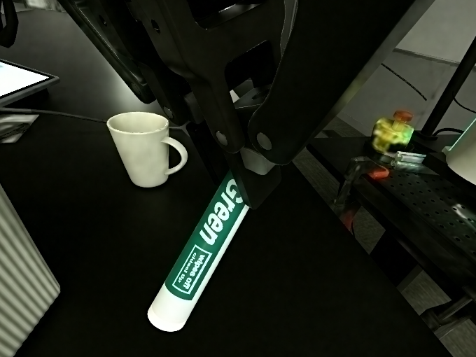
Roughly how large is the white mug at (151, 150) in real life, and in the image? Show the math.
True size: about 12.2 cm
Edges: (132, 112), (166, 180)
Size in the image = sqrt((166 - 132)^2 + (180 - 112)^2) = 76 px
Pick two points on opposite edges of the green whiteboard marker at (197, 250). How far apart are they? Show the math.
True size: about 1.7 cm
Edges: (186, 244), (218, 262)
Size in the image = sqrt((218 - 186)^2 + (262 - 244)^2) = 37 px
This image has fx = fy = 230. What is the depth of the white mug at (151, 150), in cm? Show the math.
Distance = focal length * true size / size in the image = 230 * 12.2 / 76 = 36.9 cm
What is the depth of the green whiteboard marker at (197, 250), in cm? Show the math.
Distance = focal length * true size / size in the image = 230 * 1.7 / 37 = 10.6 cm
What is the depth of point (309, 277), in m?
0.301
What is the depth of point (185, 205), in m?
0.372
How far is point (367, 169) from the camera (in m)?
0.397
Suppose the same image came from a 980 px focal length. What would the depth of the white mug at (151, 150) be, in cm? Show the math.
Distance = focal length * true size / size in the image = 980 * 12.2 / 76 = 157.3 cm
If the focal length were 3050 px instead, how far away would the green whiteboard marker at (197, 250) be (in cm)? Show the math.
Distance = focal length * true size / size in the image = 3050 * 1.7 / 37 = 140.1 cm
